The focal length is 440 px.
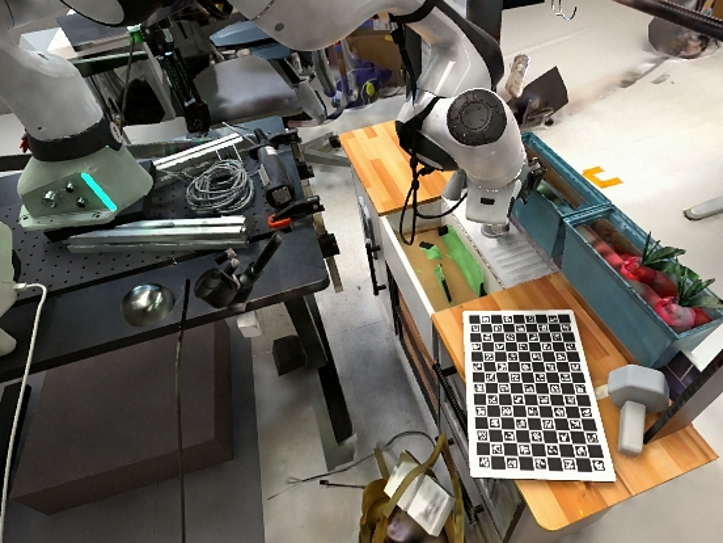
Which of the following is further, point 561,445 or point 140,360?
point 140,360

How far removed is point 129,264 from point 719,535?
4.691 ft

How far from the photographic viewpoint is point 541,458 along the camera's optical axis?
61.2cm

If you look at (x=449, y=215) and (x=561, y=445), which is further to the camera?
(x=449, y=215)

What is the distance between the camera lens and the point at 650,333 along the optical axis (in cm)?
59.8

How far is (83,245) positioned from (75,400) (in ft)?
2.316

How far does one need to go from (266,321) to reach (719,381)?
4.492ft

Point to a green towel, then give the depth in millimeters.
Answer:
[452,239], 1058 millimeters

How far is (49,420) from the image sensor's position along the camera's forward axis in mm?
1290

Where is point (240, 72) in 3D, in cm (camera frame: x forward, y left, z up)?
(191.0, 49.4, 82.1)

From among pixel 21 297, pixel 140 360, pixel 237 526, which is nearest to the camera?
pixel 21 297

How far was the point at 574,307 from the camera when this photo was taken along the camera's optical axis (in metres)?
0.793

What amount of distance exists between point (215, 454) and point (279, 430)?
18.3cm

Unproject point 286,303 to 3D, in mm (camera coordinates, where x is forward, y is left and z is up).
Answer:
(1137, 186, -83)

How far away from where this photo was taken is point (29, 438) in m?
1.259

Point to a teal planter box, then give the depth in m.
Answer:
[634, 312], 0.618 m

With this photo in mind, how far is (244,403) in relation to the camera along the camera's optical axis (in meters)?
1.406

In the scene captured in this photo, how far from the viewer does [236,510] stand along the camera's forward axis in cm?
118.6

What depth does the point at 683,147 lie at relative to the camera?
6.674 ft

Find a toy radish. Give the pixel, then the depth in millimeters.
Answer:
(650,265), 611 millimeters
